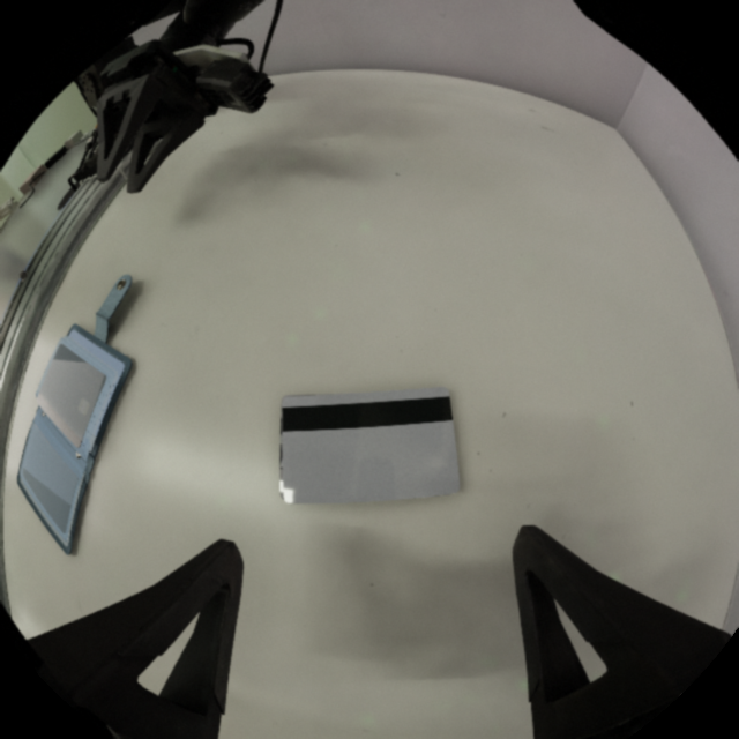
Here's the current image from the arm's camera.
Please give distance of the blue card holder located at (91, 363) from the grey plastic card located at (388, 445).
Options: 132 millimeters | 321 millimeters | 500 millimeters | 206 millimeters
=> 206 millimeters
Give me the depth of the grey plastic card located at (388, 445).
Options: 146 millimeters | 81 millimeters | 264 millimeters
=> 146 millimeters
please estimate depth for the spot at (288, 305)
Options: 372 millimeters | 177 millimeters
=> 177 millimeters
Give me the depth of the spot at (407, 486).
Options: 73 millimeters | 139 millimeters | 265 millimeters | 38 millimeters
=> 139 millimeters
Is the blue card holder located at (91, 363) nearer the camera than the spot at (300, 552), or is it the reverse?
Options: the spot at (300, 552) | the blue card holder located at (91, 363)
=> the spot at (300, 552)
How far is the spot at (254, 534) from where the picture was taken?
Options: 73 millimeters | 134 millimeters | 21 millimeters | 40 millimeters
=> 134 millimeters
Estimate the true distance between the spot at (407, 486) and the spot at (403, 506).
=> 10 millimeters
